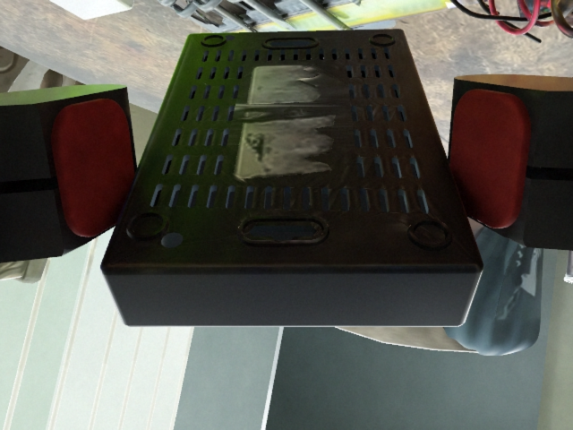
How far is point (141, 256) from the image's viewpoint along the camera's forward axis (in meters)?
0.128

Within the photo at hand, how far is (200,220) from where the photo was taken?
5.37 inches

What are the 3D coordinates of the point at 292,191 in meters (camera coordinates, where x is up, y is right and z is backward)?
(0.007, 0.002, -0.144)

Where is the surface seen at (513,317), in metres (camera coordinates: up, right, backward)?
(-0.179, 0.397, -0.898)

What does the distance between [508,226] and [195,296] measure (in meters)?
0.082

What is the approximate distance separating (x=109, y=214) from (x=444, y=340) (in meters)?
0.932

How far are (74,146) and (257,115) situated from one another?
0.066 m

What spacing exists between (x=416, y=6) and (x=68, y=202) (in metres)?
0.231

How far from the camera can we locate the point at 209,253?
128 millimetres

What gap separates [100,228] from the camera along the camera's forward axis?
138 mm

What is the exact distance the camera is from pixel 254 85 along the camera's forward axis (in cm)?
18.8

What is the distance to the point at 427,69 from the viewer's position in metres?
0.421

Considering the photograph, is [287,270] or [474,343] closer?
[287,270]

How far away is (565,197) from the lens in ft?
0.396

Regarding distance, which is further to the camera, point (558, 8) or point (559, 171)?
point (558, 8)

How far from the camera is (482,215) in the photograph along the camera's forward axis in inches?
5.42

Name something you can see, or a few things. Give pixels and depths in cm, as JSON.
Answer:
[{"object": "black electronic box", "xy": [312, 164], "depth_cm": 15.2}, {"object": "small screwdriver", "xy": [250, 30], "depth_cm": 36.9}]

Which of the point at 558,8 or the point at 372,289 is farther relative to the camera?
the point at 558,8
